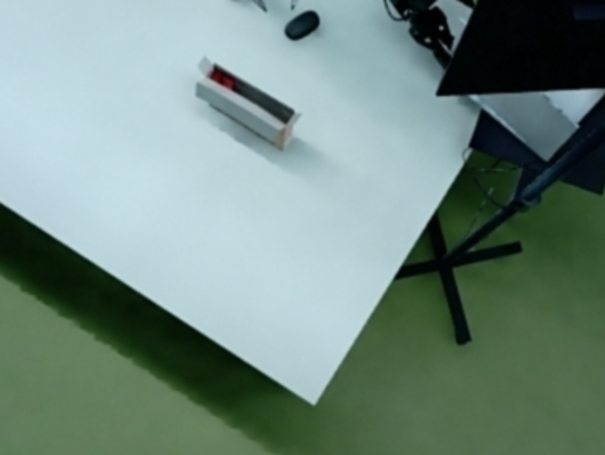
For this image, is the red coffee carton at (255, 109) less than 7ft away from the camera? Yes or no?
Yes.

Looking at this photo, is point (298, 45) or point (36, 452) farther from where the picture was taken?
Point (36, 452).

closest to cam between point (598, 426) and point (267, 323)?
Point (267, 323).

What's the distance to point (486, 27) from the camera position?
Approx. 4.0ft.

Distance of point (359, 413) from the lens?
Approx. 7.9ft.

Distance from the red coffee carton at (255, 109) to point (391, 430)?
Approx. 4.3ft.

